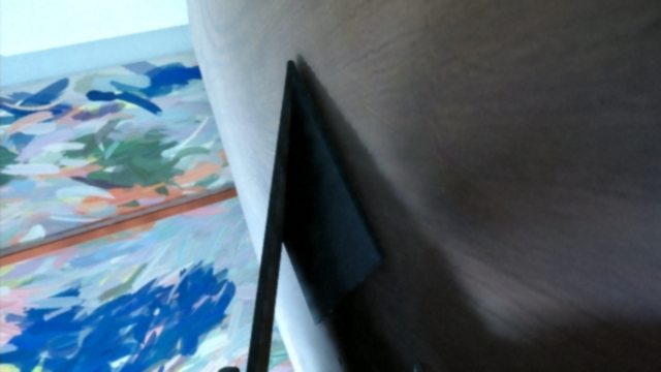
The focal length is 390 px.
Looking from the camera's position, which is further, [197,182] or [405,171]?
[197,182]

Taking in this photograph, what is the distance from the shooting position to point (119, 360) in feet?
3.25

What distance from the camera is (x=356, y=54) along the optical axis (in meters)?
0.09

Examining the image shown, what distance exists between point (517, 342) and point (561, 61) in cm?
4.7

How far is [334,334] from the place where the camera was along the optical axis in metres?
0.24

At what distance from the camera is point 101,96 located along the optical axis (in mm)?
893

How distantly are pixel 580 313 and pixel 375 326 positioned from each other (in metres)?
0.10

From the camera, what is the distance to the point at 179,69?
0.94m

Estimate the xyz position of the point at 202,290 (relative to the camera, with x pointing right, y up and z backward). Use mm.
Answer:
(-334, -274, -1030)

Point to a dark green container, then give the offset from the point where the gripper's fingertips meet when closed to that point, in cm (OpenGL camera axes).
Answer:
(344,235), offset (0.5, 2.8, -4.9)

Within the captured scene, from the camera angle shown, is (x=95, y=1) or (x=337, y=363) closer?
(x=337, y=363)

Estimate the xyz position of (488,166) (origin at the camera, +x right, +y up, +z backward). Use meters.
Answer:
(0.024, 0.003, -0.060)

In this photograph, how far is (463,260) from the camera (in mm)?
75

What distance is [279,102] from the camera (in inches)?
7.55

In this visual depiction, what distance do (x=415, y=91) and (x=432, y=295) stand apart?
0.158 ft

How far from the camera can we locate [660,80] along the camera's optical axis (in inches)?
1.38

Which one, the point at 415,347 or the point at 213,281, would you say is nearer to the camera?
the point at 415,347

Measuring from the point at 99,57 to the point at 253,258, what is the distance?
0.60 m
